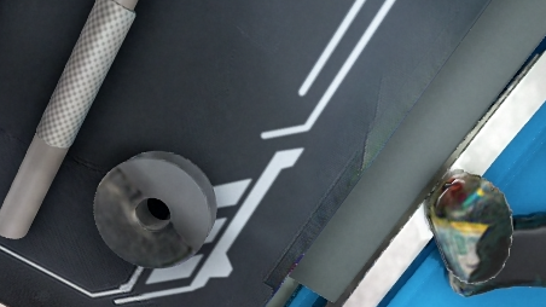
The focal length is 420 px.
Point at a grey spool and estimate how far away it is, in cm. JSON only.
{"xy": [118, 196], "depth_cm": 10.6}
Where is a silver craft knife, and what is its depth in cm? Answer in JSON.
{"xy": [104, 48], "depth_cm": 9.6}
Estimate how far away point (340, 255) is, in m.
0.127
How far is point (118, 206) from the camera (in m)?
0.107
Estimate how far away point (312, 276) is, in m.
0.130
